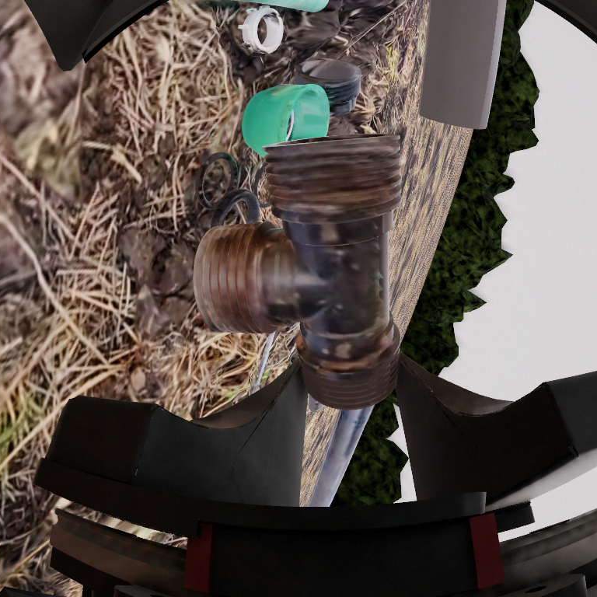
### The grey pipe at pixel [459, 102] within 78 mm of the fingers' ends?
No.

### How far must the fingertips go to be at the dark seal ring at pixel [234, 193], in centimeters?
The gap is 15.1 cm.

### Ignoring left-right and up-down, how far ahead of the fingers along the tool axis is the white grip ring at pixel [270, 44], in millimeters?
Around 170 mm to go.

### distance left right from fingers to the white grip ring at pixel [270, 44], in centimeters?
5.0 cm left or so.

